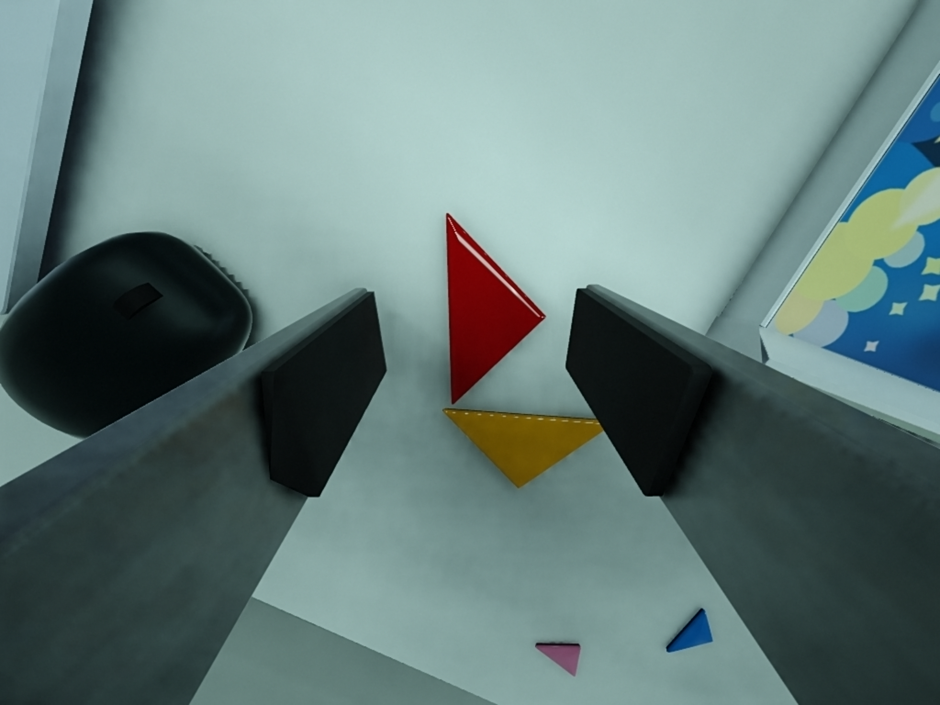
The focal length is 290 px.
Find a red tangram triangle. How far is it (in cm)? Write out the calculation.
Pixel: (487, 324)
Opposite edges: (448, 308), (536, 306)
Size in the image = sqrt((536 - 448)^2 + (308 - 306)^2) = 88 px
Physical size ≈ 3.7 cm
Distance from the camera = focal length * physical size / size in the image = 290 * 3.7 / 88 = 12.2 cm
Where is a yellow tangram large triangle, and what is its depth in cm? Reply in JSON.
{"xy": [509, 443], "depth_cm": 13.8}
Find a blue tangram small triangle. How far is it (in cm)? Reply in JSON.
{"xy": [693, 634], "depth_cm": 17.5}
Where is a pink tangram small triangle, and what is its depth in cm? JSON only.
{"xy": [557, 651], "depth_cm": 18.0}
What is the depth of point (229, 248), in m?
0.118
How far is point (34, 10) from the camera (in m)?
0.084
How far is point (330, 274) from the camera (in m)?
0.121
